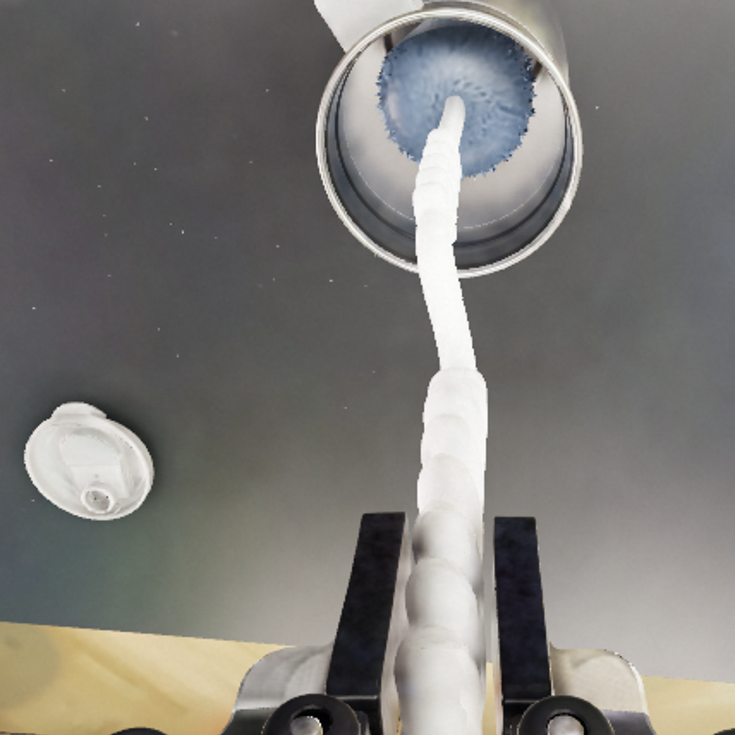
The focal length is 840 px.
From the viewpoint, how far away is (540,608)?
0.369 feet

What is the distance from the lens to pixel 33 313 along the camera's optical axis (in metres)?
0.59

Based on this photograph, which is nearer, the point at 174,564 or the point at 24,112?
the point at 24,112

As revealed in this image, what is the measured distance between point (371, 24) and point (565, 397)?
14.00 inches

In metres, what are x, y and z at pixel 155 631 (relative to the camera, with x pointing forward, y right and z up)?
(0.734, -0.176, -0.228)

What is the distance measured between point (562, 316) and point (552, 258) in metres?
0.04

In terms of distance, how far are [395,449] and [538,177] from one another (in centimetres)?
31.8

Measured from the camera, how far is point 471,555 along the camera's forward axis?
126 millimetres

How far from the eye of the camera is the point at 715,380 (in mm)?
546

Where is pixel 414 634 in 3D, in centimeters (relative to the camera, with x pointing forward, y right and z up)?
(11.2, 0.7, -3.7)

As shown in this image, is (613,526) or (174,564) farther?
(174,564)

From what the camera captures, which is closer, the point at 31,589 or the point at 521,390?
the point at 521,390

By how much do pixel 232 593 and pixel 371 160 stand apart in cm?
46.0

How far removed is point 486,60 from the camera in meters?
0.30

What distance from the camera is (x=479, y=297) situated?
539 millimetres

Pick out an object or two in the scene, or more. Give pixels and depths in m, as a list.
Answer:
- plastic lid (91,445): 0.624 m
- white twisted utensil (467,90): 0.300 m

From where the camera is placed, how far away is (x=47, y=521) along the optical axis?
2.237 feet

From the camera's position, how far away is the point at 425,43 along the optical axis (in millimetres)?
300
